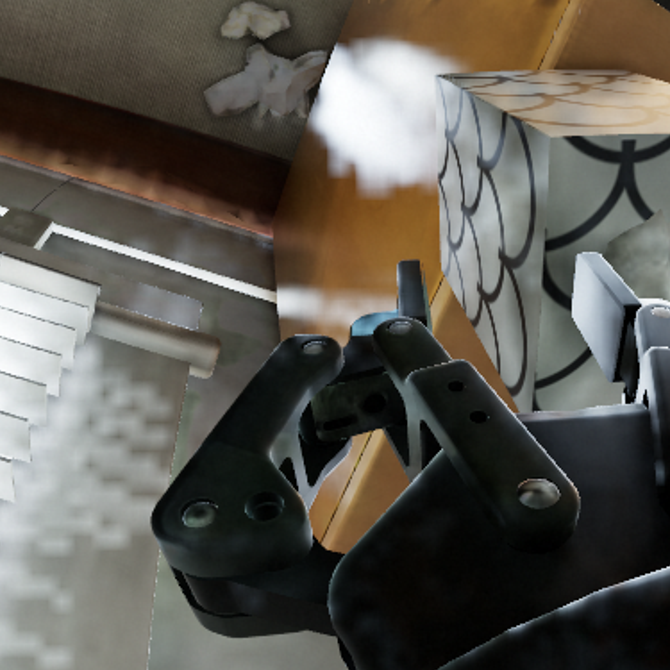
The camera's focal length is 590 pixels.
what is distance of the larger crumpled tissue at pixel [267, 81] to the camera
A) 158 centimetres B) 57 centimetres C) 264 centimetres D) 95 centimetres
D)
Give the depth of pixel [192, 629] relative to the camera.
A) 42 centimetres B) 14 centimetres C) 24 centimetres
A)
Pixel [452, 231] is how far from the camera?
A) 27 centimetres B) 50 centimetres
A)
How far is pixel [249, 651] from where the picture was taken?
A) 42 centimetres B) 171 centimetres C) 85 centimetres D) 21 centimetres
A)
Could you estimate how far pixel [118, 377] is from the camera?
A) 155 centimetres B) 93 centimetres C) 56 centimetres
C)
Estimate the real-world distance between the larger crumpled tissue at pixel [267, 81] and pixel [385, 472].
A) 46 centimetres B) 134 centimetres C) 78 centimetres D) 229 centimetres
C)
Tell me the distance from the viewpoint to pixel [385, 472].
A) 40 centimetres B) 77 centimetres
A)
